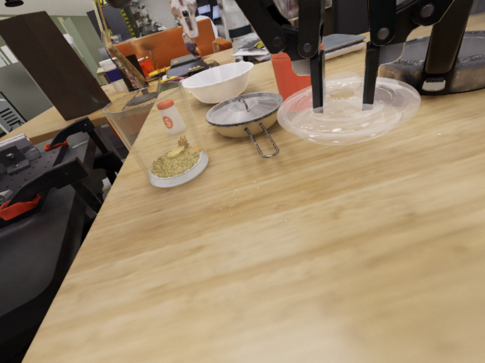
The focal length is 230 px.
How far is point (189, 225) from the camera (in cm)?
21.6
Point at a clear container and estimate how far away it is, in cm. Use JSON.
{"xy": [170, 120], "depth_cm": 23.1}
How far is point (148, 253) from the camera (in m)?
0.201
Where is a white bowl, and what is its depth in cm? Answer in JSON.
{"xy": [214, 84], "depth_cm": 42.3}
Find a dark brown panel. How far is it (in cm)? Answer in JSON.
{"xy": [67, 86], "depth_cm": 96.4}
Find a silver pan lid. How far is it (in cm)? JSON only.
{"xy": [249, 111], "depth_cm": 32.8}
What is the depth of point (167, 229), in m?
0.219
